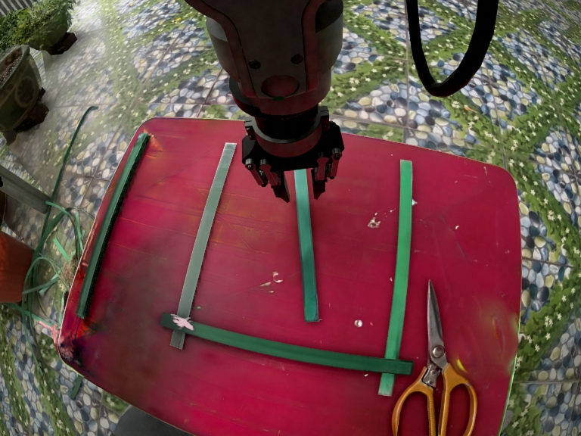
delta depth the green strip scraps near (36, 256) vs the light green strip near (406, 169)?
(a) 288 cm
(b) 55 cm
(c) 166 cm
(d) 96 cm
b
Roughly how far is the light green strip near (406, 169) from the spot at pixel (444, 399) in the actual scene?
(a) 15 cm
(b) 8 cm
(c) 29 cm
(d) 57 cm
c
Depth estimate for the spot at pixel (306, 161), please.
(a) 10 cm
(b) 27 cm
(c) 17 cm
b
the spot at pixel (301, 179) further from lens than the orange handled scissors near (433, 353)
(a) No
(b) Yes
b
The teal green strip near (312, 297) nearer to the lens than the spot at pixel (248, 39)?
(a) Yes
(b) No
b
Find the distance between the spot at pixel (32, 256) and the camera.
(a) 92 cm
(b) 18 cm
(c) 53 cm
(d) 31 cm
a
